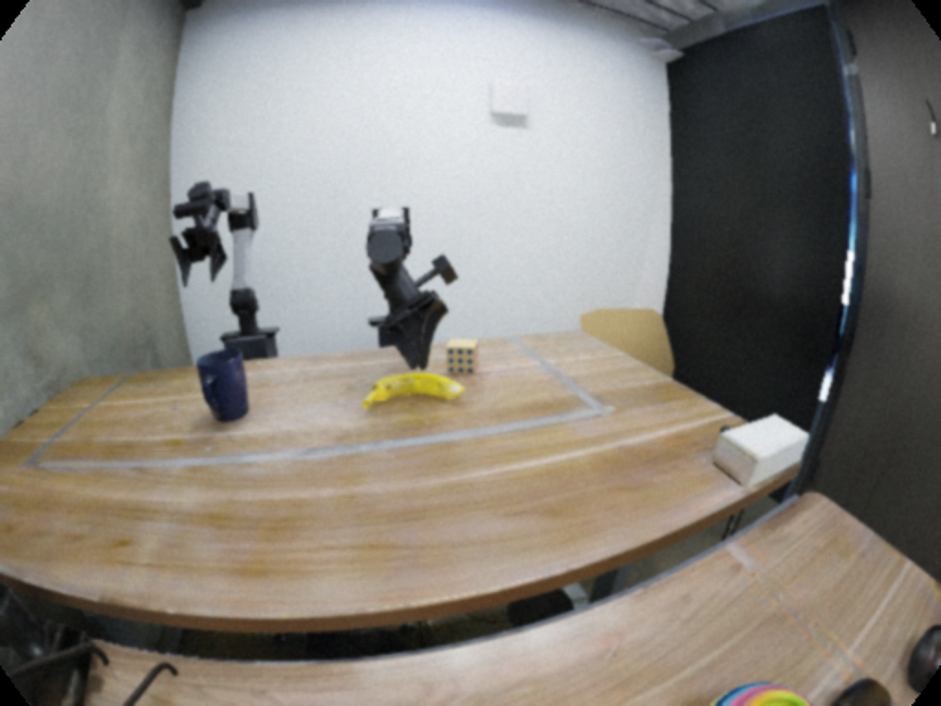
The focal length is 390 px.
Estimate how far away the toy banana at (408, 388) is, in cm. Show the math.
Physical size ≈ 14.5 cm
Endpoints: (371, 392), (457, 383)
Apparent size = sqrt((457 - 371)^2 + (392 - 383)^2) = 86 px
Depth = focal length * physical size / apparent size = 390 * 14.5 / 86 = 65.8 cm
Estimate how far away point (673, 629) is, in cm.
25.4
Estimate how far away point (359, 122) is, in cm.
143.5
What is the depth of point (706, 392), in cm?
188.8
